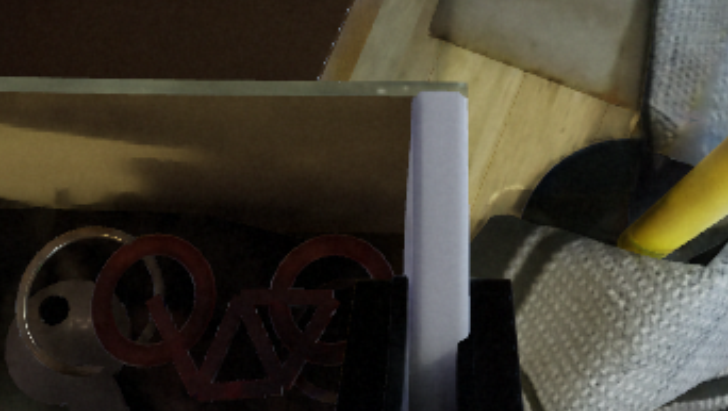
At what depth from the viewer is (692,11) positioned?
1.70 meters

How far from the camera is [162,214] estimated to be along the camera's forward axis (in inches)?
7.89

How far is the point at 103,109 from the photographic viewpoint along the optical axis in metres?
0.15

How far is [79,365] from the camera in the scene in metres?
0.18

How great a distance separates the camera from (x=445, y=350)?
131 millimetres

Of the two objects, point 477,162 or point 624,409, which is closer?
point 624,409

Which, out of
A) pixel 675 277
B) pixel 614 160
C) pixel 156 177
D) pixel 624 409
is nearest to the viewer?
pixel 156 177

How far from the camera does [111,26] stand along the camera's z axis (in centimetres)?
23.3

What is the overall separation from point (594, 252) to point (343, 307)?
135.8 cm

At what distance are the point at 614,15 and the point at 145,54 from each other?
5.321 ft

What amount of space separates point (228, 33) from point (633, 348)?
131.7cm

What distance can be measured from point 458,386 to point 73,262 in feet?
0.31

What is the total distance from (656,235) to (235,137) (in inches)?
51.17

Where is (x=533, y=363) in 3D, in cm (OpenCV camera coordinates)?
(24.1, 22.5, 161.5)

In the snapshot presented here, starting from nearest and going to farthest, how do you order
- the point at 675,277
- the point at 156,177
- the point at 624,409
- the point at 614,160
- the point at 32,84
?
the point at 32,84 < the point at 156,177 < the point at 675,277 < the point at 624,409 < the point at 614,160

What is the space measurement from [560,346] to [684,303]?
0.706 feet

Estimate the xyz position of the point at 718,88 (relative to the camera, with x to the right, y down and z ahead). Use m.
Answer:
(0.526, -0.174, 1.657)

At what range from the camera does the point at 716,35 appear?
1688mm

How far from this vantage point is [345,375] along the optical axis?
4.99 inches

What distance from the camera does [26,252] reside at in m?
0.20

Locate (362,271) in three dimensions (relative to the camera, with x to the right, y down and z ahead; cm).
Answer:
(0.0, 1.1, 19.9)

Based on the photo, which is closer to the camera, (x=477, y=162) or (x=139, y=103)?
(x=139, y=103)
